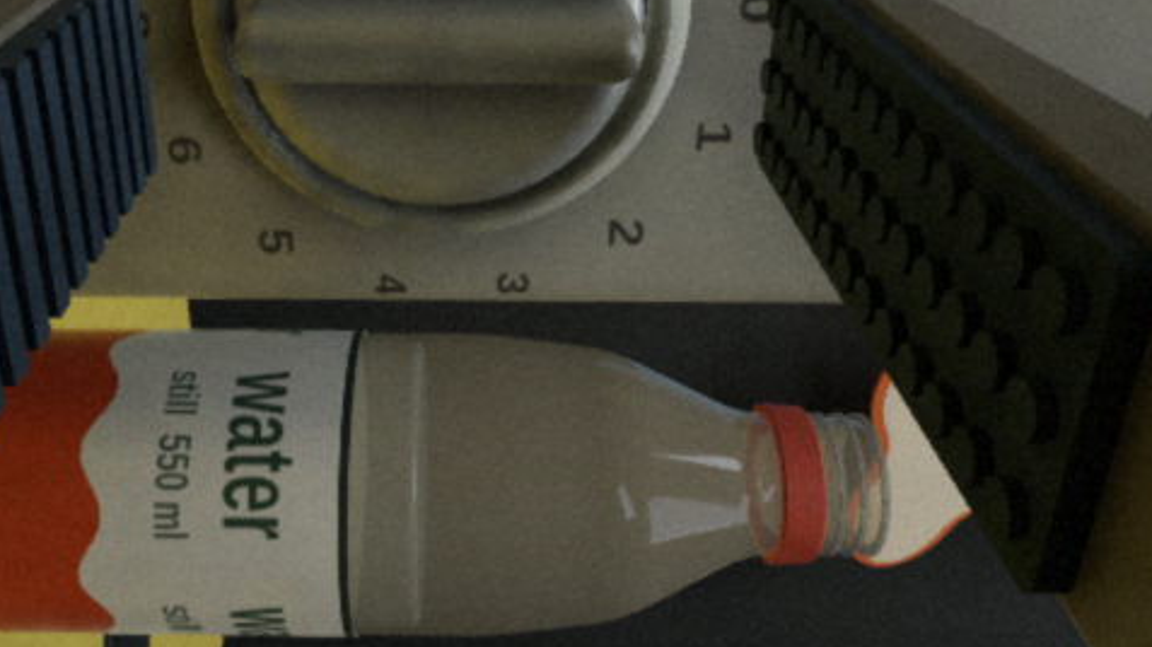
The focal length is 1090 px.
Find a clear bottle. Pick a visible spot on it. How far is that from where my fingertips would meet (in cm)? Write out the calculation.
Where the fingertips would meet: at (451, 53), depth ≈ 10.3 cm
Clear bottle: at (385, 433), depth ≈ 19.4 cm
Ahead = object depth − fingertip depth = 19.4 − 10.3 = 9.1 cm
Right of the fingertips ≈ -1.1 cm
Down from the fingertips ≈ 5.8 cm
Total distance = √(ahead² + right² + down²) = √(9.1² + (-1.1)² + 5.8²) = 10.8 cm
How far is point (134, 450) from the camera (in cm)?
19.3
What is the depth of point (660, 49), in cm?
11.6
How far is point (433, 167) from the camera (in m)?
0.119
